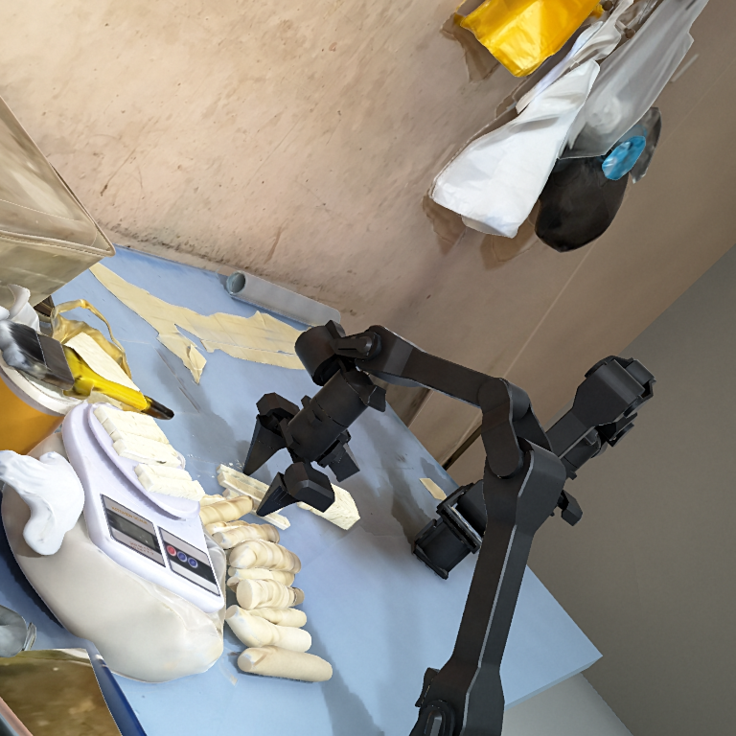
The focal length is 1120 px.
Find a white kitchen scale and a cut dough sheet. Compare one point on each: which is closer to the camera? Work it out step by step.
White kitchen scale: pixel (152, 540), depth ~ 100.4 cm
Cut dough sheet: pixel (272, 329), depth ~ 200.0 cm
Comparison: 100.4 < 200.0
Closer: white kitchen scale
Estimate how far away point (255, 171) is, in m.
1.863
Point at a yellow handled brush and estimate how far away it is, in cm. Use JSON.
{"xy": [50, 354], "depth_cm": 110.8}
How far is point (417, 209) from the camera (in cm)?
231.3
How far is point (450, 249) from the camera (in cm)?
255.7
